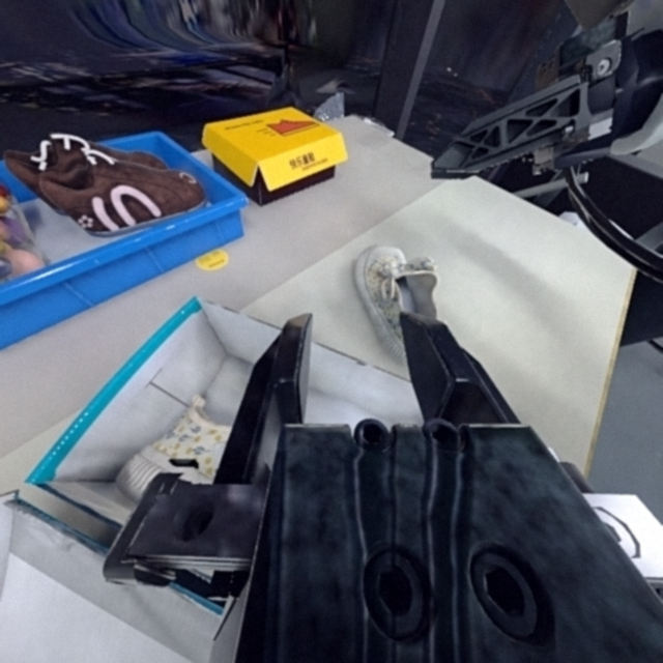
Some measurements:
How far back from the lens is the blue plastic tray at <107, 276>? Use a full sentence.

In camera coordinates, the blue plastic tray at <107, 276> has a depth of 264 millimetres.

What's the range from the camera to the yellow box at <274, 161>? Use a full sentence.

The yellow box at <274, 161> appears at a camera distance of 368 millimetres.

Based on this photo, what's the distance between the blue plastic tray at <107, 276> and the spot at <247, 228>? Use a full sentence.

The distance of the blue plastic tray at <107, 276> from the spot at <247, 228> is about 198 millimetres.

